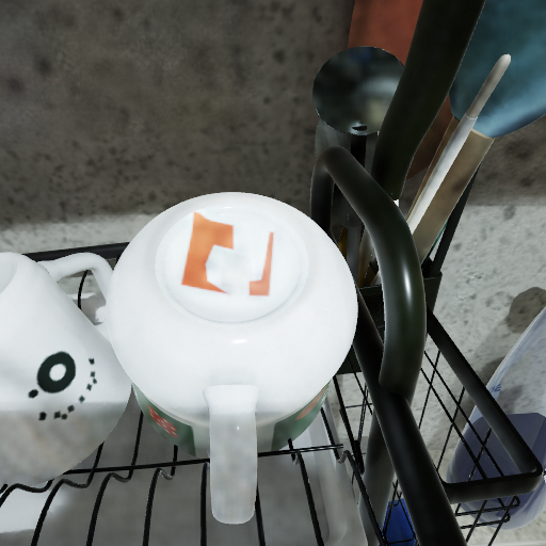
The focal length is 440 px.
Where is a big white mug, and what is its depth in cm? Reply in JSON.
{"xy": [241, 308], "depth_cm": 17.5}
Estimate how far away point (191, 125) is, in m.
0.318
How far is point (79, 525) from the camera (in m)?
0.241
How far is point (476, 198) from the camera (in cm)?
35.4
